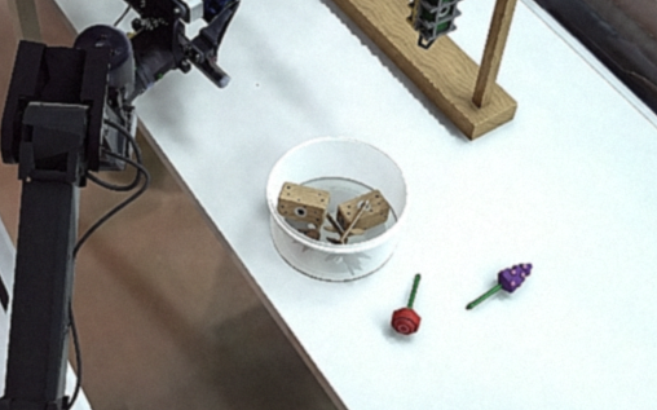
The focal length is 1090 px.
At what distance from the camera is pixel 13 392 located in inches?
36.04

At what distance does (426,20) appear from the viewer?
1.12 meters

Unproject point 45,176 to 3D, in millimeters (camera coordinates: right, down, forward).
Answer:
(-239, -24, 924)

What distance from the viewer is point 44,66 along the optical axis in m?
0.98

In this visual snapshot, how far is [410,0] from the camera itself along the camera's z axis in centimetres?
143.7

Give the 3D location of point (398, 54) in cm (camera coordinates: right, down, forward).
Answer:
(8.9, -19.0, 138.6)

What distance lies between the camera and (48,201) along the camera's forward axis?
92.8 cm

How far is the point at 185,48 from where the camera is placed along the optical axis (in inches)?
49.38

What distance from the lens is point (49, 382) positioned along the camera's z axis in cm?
91.8

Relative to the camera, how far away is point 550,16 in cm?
148.1

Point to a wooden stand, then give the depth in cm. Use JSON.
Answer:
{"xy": [457, 89], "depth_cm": 134.4}
